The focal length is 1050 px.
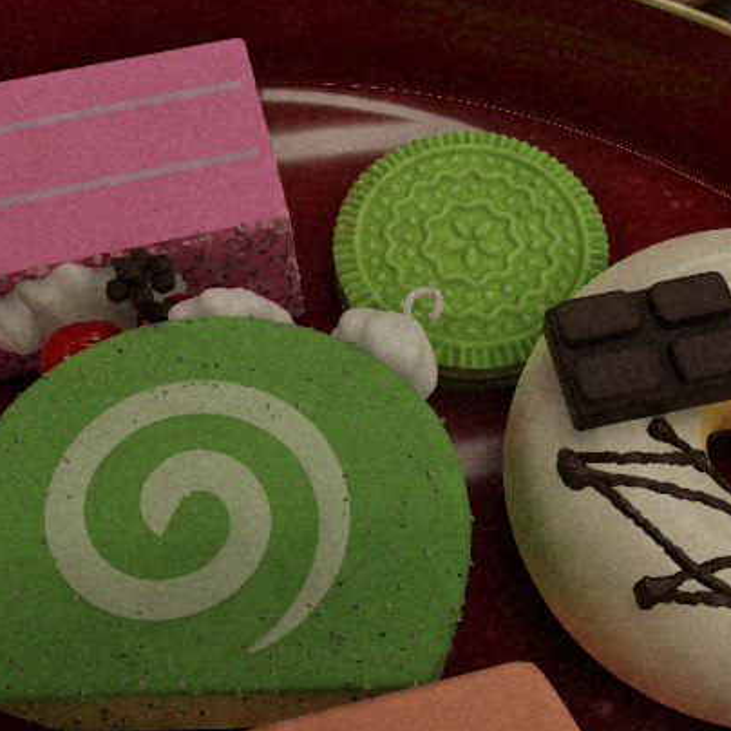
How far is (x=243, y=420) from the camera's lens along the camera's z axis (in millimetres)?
126

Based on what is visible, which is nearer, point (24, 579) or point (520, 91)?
point (24, 579)

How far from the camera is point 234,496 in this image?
0.121 m

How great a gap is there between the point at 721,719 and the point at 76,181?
11.1 centimetres

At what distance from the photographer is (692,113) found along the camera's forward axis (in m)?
0.174

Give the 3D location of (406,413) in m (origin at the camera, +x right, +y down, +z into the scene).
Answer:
(0.005, 0.006, 0.125)

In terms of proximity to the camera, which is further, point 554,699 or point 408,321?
point 408,321

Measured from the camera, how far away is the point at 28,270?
5.66 inches

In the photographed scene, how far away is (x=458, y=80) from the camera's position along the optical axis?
0.188 meters

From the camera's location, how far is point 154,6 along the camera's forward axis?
7.08 inches

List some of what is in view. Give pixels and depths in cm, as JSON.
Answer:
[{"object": "green swirl cake roll", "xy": [208, 550], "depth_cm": 11.9}, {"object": "white donut", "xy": [706, 590], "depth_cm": 12.0}]

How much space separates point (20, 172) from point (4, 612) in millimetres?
64

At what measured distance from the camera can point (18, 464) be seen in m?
0.124

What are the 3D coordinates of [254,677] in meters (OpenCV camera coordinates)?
(-0.012, 0.033, 0.113)

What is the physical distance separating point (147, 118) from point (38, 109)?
0.62 inches

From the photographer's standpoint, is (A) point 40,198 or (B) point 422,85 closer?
(A) point 40,198

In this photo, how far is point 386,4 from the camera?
179 millimetres

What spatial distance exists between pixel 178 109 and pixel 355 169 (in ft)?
0.125
